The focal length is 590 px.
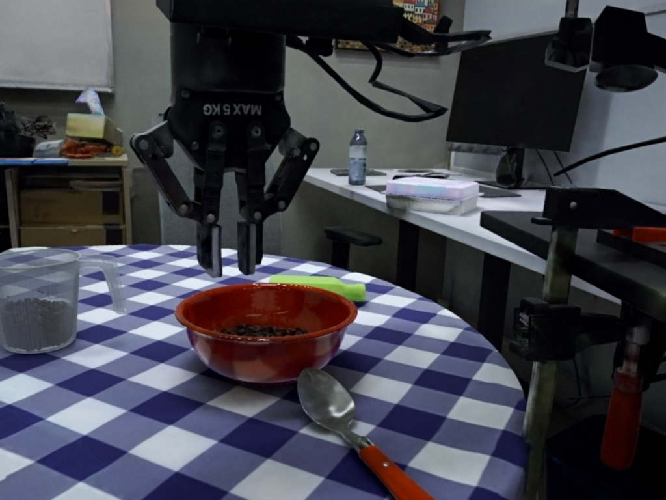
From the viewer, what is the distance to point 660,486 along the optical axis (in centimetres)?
111.1

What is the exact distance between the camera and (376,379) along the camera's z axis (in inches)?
20.75

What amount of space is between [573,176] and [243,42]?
1774 millimetres

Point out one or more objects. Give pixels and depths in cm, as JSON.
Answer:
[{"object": "screen", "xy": [529, 104], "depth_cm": 190.2}, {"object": "red bowl", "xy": [330, 318], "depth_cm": 57.9}, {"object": "clear plastic cup", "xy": [33, 301], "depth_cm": 53.8}, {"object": "box", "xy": [462, 197], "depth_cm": 140.2}, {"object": "water bottle", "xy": [354, 171], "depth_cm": 192.7}]

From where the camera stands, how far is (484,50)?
2138mm

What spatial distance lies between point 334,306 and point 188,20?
33.9 cm

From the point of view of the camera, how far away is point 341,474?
383 millimetres

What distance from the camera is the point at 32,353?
0.557 m

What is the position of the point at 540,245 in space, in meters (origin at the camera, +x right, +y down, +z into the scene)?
(0.163, -0.004, 0.463)

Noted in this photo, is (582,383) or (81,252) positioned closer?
(81,252)

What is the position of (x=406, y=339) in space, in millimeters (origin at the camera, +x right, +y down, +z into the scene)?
(78, 95, 626)

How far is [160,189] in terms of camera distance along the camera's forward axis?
38.4cm

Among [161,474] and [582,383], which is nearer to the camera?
[161,474]

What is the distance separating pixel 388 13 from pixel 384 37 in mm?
14

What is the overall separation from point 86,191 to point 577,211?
5.997 feet

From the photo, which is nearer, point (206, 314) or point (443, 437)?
point (443, 437)

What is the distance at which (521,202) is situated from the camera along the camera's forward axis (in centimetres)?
168.7

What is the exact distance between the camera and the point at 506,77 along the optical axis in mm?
2012
